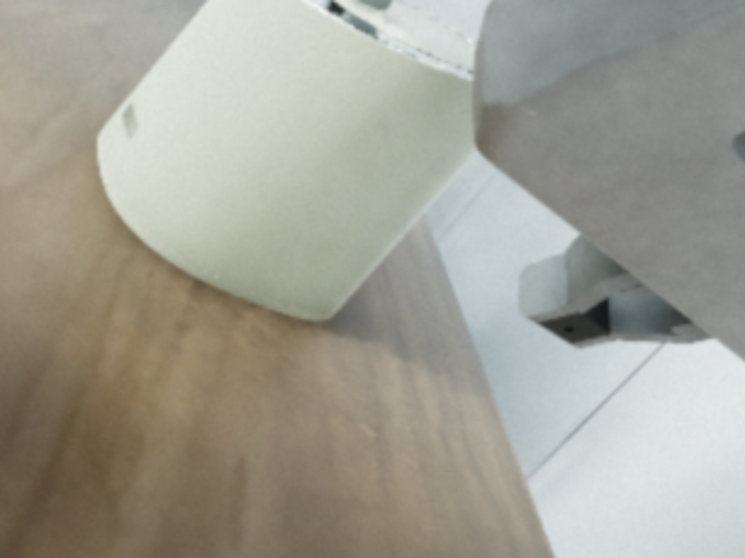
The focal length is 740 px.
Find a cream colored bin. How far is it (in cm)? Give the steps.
Pixel: (381, 123)
Endpoints: (180, 35), (411, 224)
Size in pixels = √((411 − 180)² + (224 − 35)²) = 298 px
Real size ≈ 13.4 cm
Distance from the camera = focal length × real size ÷ size in pixels = 740 × 13.4 ÷ 298 = 33.3 cm
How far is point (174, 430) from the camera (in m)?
0.234
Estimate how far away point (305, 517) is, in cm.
24.5
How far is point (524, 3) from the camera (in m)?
0.134
